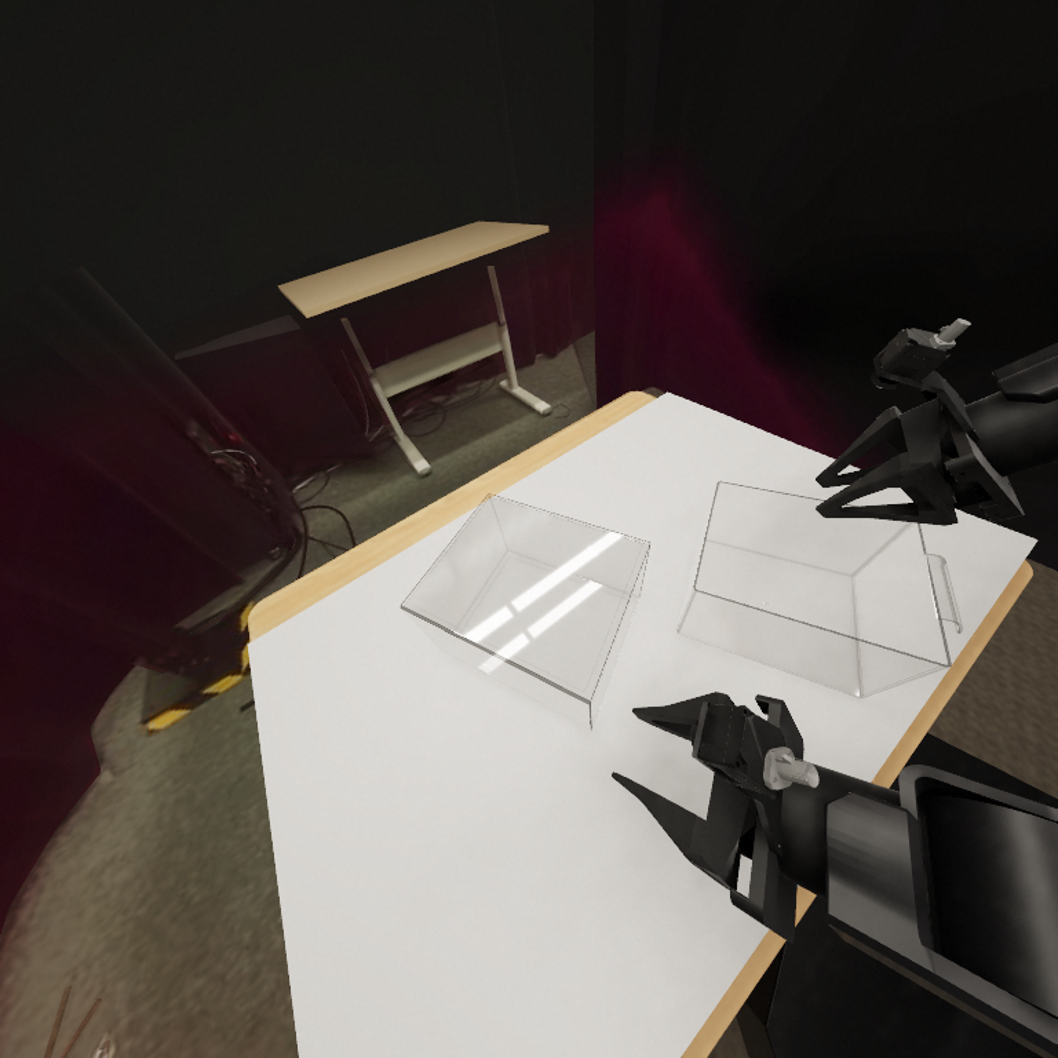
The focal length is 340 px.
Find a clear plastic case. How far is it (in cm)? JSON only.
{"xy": [518, 590], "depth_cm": 30.3}
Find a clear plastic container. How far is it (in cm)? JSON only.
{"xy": [872, 639], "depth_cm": 31.4}
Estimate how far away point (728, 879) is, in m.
0.171
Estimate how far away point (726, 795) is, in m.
0.184
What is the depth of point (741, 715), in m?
0.143
